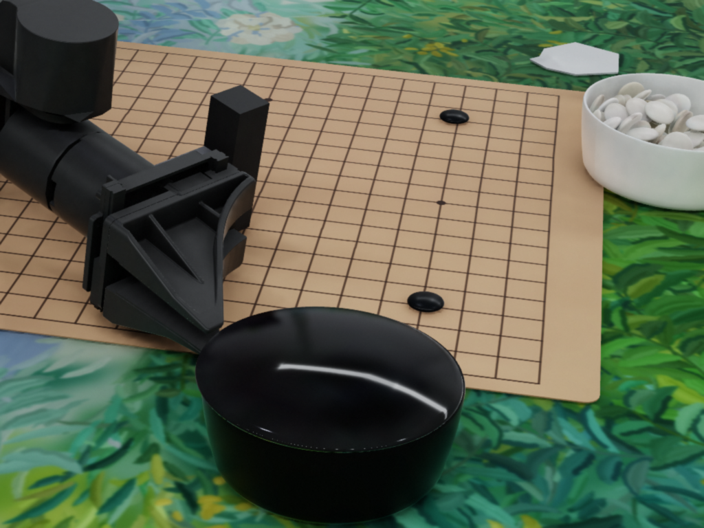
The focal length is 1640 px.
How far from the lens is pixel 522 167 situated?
1.135 metres

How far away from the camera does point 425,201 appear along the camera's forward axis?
1.081m

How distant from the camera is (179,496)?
793 mm

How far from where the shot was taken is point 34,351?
89.8cm

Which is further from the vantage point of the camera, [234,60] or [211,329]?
[234,60]

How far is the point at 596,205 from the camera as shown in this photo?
1.090 metres

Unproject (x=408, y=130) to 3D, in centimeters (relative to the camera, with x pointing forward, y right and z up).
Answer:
(117.7, 4.1, 9.6)

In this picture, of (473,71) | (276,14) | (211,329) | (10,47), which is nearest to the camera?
(211,329)

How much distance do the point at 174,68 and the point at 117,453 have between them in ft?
1.633

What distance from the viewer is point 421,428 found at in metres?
0.763

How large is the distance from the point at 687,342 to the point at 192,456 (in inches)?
12.02

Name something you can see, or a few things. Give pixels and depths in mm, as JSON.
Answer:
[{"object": "black bowl lid", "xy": [320, 399], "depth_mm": 766}, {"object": "black stone", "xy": [415, 298], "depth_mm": 958}]

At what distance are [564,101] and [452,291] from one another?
31.5 cm

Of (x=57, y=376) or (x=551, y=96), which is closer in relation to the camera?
(x=57, y=376)

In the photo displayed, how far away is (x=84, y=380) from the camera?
0.876 metres

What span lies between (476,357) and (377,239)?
0.471ft

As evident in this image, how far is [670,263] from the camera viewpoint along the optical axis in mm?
1030

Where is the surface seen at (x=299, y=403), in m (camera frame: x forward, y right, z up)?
(0.764, -0.024, -0.065)
